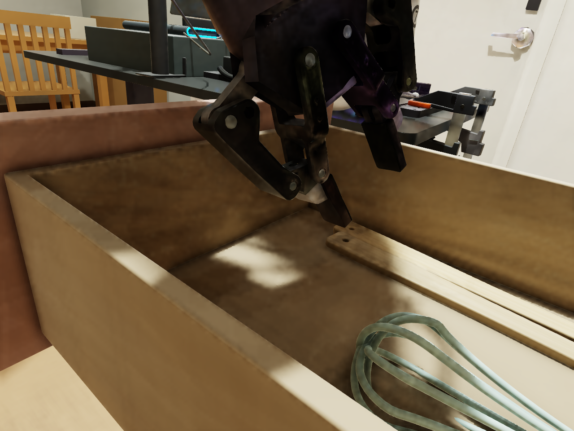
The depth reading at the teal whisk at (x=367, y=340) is 17.7 centimeters.
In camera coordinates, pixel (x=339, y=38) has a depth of 17.8 centimeters.
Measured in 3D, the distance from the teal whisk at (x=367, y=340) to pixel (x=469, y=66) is 195.7 centimeters.
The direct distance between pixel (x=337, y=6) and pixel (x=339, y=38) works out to 1.7 centimeters.
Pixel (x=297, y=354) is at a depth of 19.1 centimeters.
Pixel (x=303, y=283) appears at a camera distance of 24.9 centimeters.
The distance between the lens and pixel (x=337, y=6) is 17.9 centimeters.
